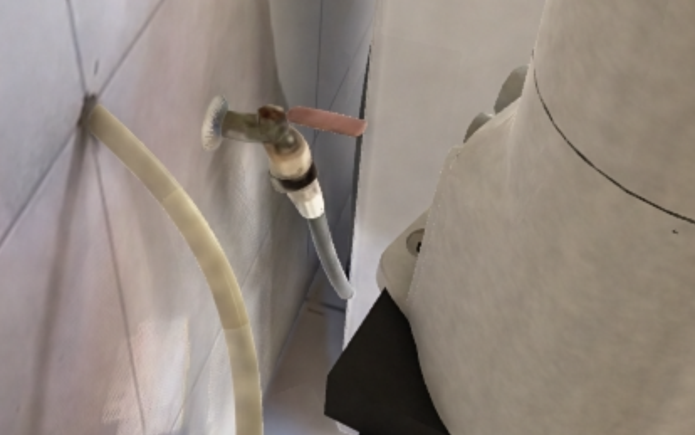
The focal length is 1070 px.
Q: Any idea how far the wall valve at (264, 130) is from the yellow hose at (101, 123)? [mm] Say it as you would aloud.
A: Two hundred thirty-five millimetres.
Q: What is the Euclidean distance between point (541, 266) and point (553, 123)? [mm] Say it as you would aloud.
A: Forty-six millimetres.
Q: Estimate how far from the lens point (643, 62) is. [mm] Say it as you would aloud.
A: Two hundred forty-seven millimetres.
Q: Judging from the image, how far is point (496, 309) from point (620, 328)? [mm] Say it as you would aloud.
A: Forty-seven millimetres.
